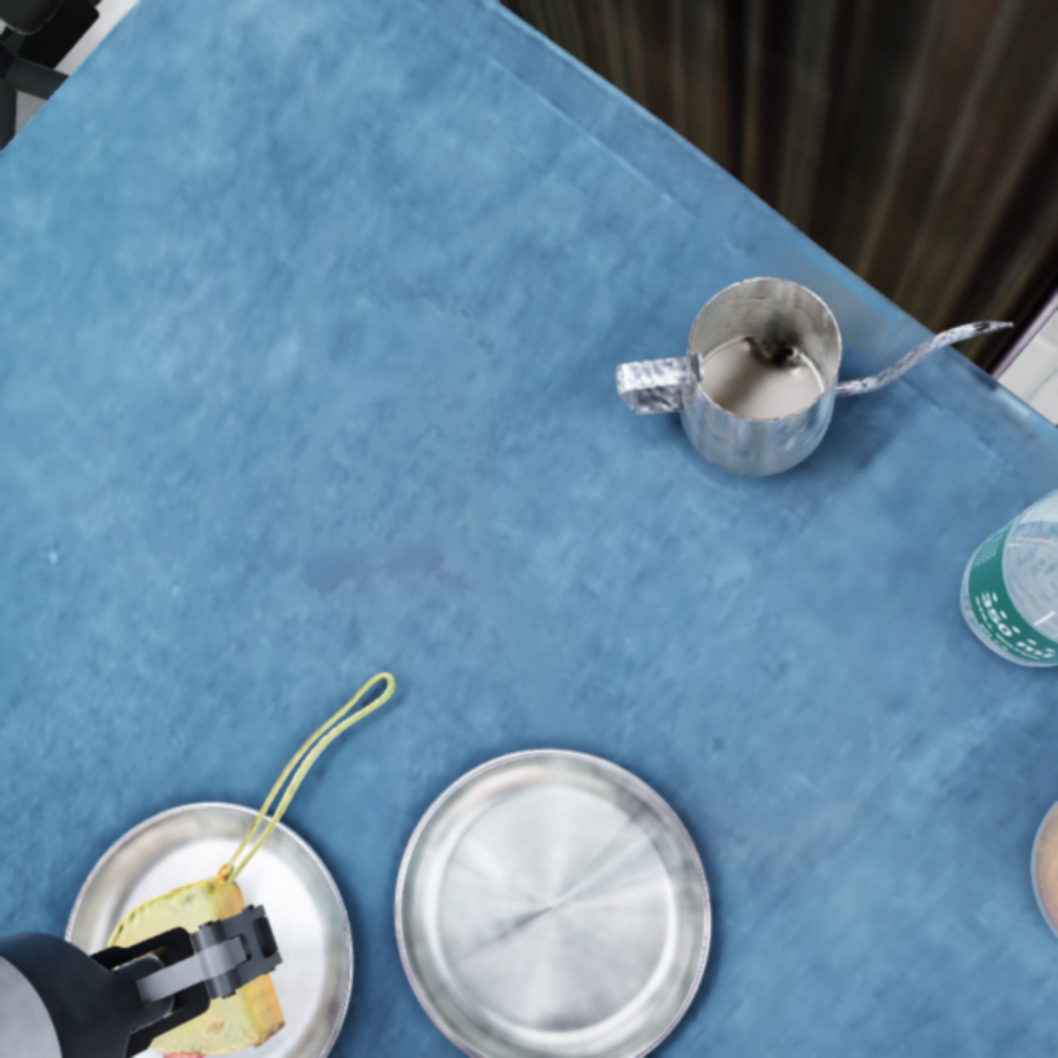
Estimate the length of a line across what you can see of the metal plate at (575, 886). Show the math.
Actual size ≈ 13.9 cm
Edge pixels: (393, 903), (710, 903)
Size in pixels = 710 − 393 = 317 px
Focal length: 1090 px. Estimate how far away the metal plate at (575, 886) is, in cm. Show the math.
Distance from the camera = focal length × actual size / size in pixels = 1090 × 13.9 / 317 = 47.8 cm
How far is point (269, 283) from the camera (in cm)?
56.5
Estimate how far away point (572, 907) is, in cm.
48.3
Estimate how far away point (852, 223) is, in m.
0.673
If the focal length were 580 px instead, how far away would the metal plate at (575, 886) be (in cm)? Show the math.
Distance from the camera = focal length × actual size / size in pixels = 580 × 13.9 / 317 = 25.4 cm
